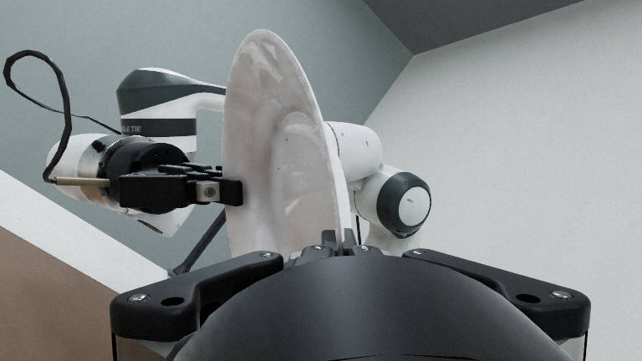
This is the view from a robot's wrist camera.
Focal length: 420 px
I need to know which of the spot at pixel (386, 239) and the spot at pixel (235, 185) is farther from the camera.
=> the spot at pixel (386, 239)
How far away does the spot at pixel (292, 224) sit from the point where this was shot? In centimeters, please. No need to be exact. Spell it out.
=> thirty centimetres
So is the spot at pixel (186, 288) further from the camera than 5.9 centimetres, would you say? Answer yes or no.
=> yes
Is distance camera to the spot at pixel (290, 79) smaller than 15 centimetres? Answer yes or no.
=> no
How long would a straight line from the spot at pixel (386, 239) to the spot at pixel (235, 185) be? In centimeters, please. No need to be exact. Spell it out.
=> fifty centimetres
